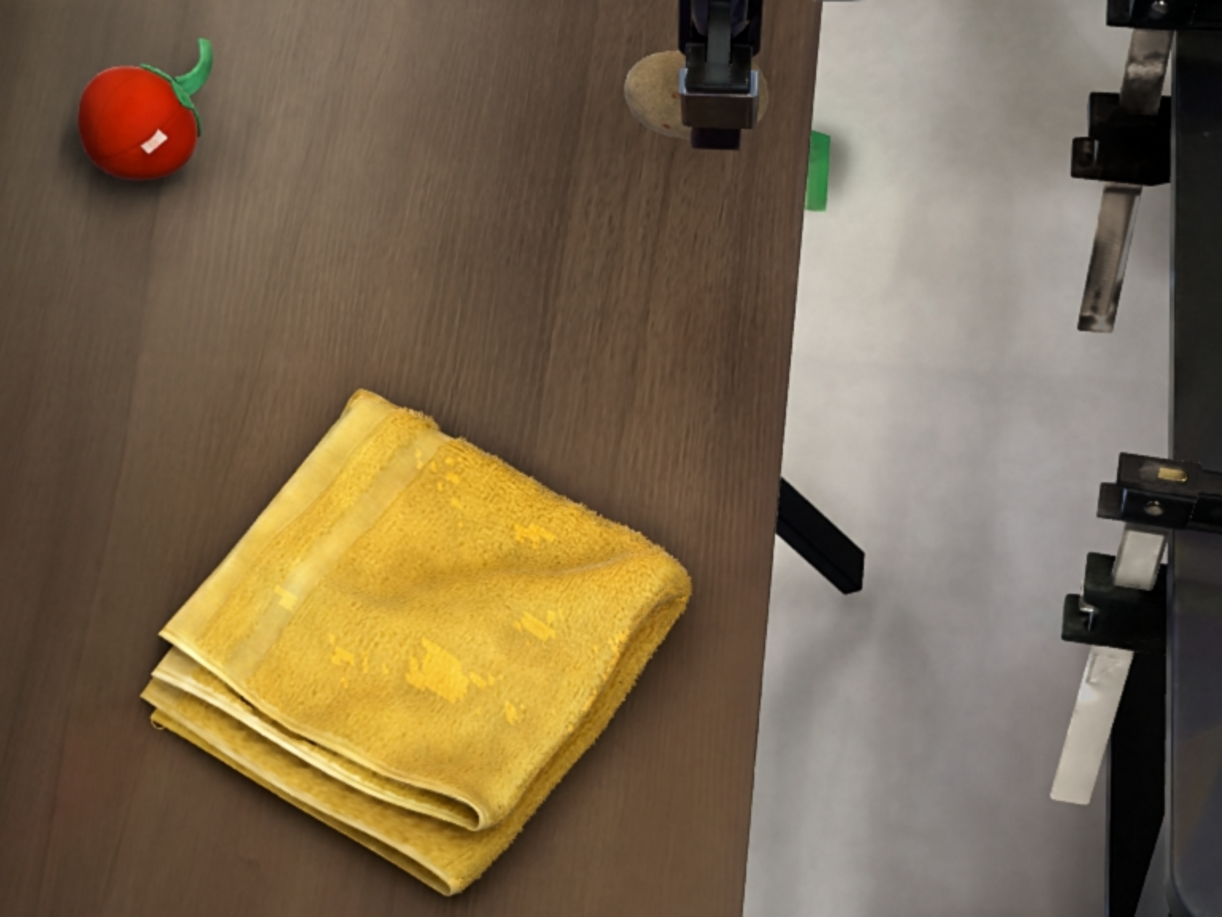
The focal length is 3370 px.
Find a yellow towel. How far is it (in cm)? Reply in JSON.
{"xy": [408, 680], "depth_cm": 138.6}
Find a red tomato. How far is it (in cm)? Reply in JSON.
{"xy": [137, 140], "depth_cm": 150.9}
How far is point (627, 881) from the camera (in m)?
1.355
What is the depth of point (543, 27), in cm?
159.5
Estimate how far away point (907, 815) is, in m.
2.158
